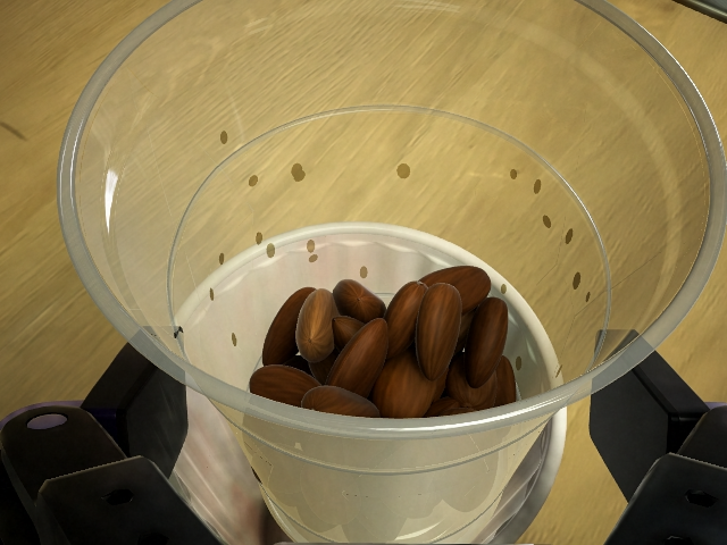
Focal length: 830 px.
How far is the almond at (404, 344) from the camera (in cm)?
18.2
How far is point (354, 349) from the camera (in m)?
0.178
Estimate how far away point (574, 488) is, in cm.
29.8
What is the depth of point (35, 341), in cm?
32.6
